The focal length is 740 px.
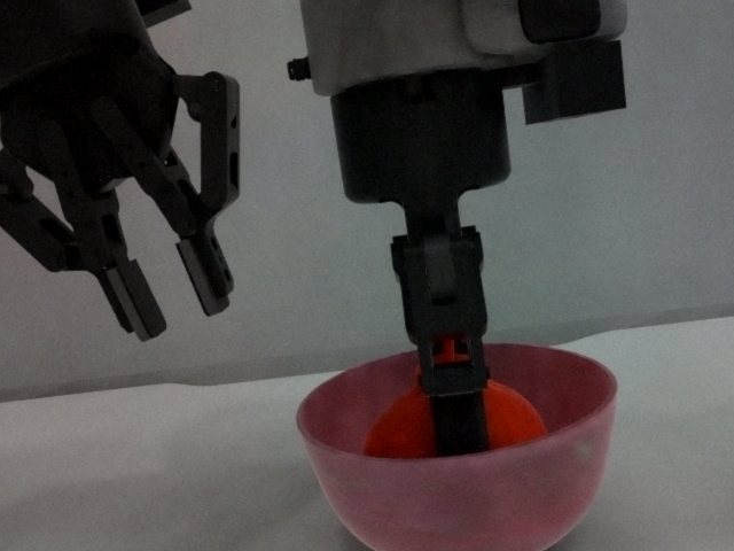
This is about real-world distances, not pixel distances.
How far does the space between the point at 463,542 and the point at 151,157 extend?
20.8 centimetres

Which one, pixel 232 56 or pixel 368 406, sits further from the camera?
pixel 232 56

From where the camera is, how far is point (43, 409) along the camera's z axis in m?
0.663

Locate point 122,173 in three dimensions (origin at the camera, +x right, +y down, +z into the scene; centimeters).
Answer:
(-11.0, -4.6, 33.3)

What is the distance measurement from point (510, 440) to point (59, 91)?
24.9cm

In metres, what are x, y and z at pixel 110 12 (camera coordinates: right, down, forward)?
(-0.108, -0.111, 0.312)

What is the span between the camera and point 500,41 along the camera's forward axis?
0.282m

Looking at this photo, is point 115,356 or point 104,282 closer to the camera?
point 104,282

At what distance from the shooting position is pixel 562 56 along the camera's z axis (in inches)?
10.73

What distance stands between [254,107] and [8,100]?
315 millimetres

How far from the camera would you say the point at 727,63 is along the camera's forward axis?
600 mm

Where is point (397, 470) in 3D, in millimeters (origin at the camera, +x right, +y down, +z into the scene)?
(12, 74, 280)

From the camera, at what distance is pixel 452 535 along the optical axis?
0.287 m

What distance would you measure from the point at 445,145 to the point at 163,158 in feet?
0.445

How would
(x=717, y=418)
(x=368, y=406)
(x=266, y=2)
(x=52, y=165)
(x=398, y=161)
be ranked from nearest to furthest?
(x=398, y=161), (x=52, y=165), (x=368, y=406), (x=717, y=418), (x=266, y=2)

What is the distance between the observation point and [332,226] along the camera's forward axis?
2.126 ft

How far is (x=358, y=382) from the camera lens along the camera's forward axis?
400 millimetres

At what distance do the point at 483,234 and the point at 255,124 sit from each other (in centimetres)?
21.9

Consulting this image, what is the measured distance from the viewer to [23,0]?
29.5cm

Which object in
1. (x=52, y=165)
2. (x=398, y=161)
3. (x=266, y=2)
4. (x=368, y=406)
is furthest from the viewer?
(x=266, y=2)

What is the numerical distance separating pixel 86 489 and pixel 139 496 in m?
0.046

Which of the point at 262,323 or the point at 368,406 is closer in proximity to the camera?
the point at 368,406

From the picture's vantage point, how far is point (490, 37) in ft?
0.919
